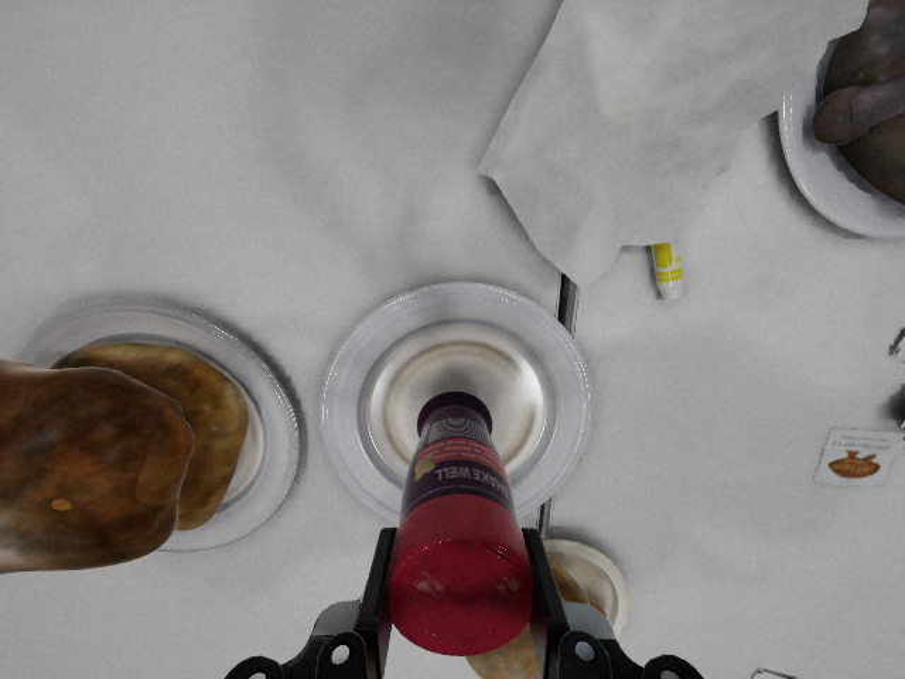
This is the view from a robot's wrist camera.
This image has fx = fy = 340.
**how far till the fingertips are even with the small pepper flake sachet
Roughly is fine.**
13 centimeters

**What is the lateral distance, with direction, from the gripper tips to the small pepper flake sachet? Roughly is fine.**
33 centimeters right

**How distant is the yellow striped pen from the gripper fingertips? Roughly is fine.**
20 centimeters

